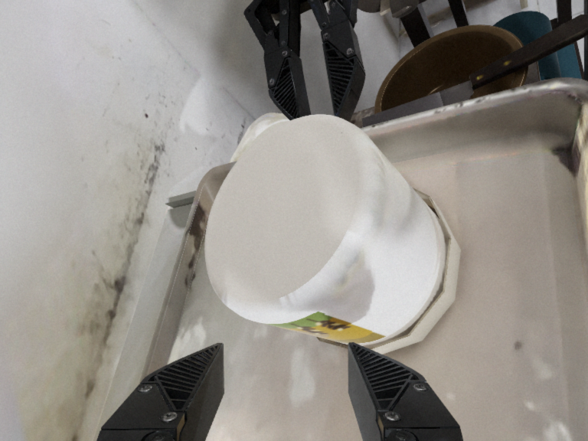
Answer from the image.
Let me know the depth of the large white bucket at x=325, y=274. Answer in inches. Leave out the unit.
Answer:
7
what is distance of pixel x=441, y=390 to the camera
Answer in inches. Leave out the unit.
Answer:
10
Depth estimate for pixel x=445, y=211, please. Answer in inches. Leave out the unit.
Answer:
12
Measure pixel x=441, y=390 to the large white bucket at x=325, y=274, straight line. Answer in inches. Leave out the unit.
Answer:
6
Is it pixel x=317, y=256 or pixel x=496, y=107 that's closer to the camera?
Answer:
pixel x=317, y=256
